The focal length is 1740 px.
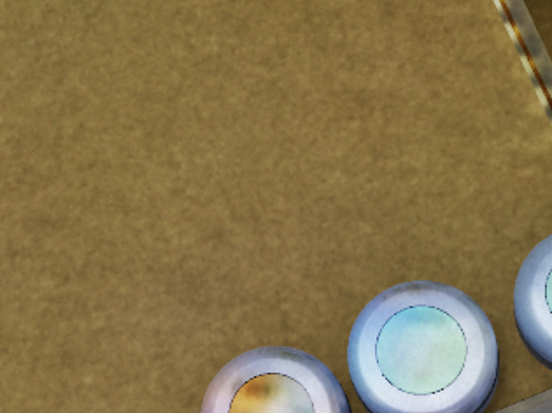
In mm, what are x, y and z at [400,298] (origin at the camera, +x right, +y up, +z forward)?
(59, -44, 830)

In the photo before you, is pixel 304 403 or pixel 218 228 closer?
pixel 304 403

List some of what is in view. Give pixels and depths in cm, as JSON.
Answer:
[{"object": "blue light button", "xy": [460, 394], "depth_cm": 81.3}]

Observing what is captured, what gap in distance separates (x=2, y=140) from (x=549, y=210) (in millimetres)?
291

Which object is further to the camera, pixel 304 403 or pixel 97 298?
pixel 97 298

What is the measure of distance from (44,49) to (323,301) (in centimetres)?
20.9

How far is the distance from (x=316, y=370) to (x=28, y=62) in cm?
24.4

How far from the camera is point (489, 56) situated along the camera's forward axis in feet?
2.956

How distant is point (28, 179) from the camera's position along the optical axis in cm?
92.1

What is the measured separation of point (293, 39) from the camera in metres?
0.921

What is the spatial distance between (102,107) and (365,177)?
0.147 meters

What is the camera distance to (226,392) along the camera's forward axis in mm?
831

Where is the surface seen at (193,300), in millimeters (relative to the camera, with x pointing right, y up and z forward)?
(-42, -48, 887)

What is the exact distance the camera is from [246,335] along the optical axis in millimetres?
878

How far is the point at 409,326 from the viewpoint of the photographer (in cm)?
82.3

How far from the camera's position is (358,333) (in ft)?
2.718

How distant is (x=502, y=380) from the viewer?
0.850 meters
